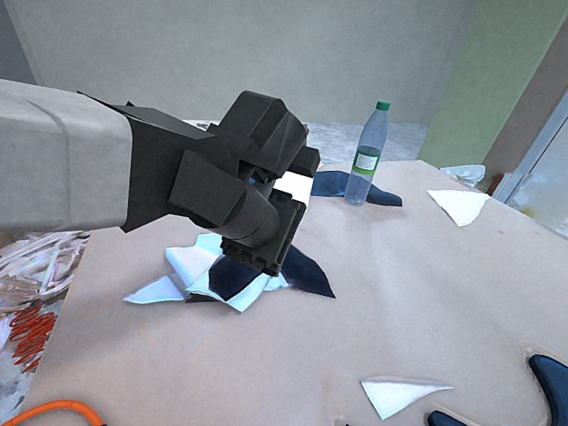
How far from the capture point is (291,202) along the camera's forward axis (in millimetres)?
299

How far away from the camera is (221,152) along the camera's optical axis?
15.5 cm

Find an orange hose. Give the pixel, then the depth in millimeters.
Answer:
(94, 417), 275 millimeters

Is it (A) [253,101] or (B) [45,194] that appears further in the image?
(A) [253,101]

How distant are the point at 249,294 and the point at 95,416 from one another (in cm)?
23.1

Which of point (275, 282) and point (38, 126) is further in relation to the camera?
point (275, 282)

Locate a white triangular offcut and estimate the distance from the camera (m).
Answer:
[471,202], 0.844 m

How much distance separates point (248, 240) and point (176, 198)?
12.5 cm

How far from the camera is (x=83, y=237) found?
58.06 inches

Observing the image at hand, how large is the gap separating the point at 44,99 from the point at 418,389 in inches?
18.56

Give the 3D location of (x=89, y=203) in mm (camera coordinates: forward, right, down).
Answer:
(110, -85, -4)

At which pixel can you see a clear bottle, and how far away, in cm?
[363,178], 68.7 cm

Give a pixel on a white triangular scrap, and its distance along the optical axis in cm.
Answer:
[385, 400], 33.0 cm

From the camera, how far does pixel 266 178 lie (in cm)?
22.6

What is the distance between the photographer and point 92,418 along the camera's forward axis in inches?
10.80

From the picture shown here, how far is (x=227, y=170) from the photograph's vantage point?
165mm

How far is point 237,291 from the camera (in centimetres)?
42.7

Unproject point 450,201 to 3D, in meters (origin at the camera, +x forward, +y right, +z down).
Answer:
(0.830, 0.550, -0.038)

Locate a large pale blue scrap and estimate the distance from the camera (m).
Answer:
[185, 259], 0.471 m

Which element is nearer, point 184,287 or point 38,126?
point 38,126

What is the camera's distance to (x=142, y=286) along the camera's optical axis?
43.3 centimetres

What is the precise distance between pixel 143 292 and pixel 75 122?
40.0cm
